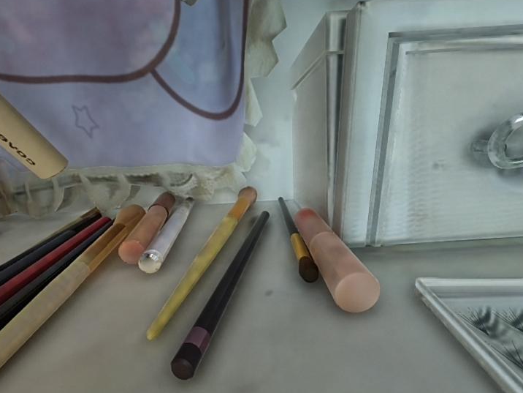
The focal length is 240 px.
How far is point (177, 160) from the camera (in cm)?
22.6
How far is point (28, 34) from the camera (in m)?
0.176
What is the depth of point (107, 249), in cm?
13.5
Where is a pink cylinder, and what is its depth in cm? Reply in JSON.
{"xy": [356, 297], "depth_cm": 8.8}
